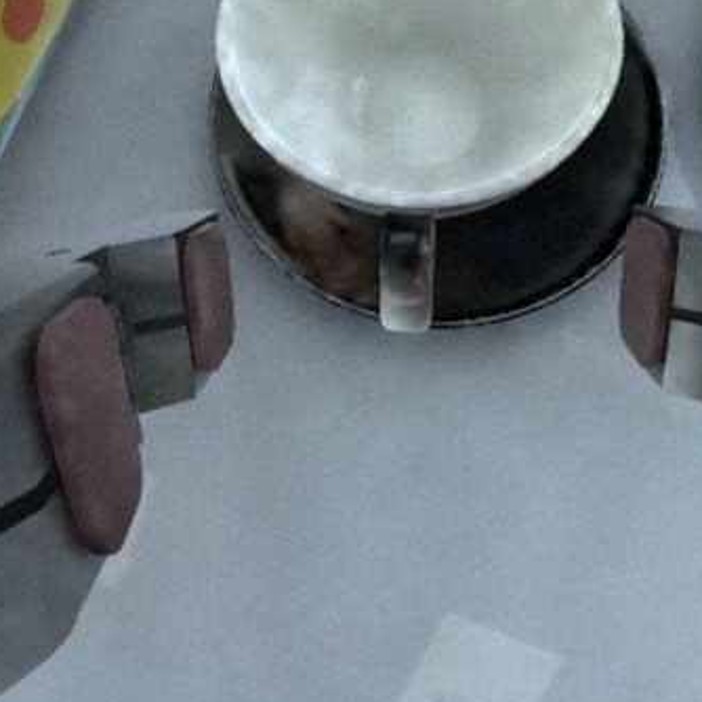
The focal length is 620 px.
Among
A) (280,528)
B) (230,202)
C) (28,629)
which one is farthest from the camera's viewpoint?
(280,528)

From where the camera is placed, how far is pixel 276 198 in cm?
20.6

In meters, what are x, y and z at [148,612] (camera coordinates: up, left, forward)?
(-0.104, 0.085, 0.228)

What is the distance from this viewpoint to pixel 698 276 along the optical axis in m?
0.10

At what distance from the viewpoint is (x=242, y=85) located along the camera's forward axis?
0.509 feet

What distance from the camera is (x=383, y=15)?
0.20 meters

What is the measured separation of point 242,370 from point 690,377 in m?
0.16

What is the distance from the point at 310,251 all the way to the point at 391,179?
37mm

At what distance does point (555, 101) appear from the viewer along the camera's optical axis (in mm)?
175

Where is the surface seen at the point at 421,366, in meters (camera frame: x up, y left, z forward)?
(-0.006, -0.025, 0.219)

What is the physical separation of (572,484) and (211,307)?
0.496 feet

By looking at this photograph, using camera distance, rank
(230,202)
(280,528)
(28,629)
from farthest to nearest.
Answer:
(280,528)
(230,202)
(28,629)

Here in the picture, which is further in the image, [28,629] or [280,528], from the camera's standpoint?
[280,528]

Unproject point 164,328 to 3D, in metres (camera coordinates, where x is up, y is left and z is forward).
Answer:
(0.005, 0.036, 0.116)

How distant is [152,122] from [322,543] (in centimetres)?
17.6

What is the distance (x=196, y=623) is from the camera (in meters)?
0.23

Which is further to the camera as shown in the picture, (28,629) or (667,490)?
(667,490)

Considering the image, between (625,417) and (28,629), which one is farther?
(625,417)

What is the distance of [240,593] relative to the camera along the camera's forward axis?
0.23 m

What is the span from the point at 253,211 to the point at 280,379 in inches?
2.40

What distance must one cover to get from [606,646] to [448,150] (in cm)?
19.9

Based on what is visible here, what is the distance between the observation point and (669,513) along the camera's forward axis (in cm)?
20.9

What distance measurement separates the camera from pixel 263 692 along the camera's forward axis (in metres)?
0.22
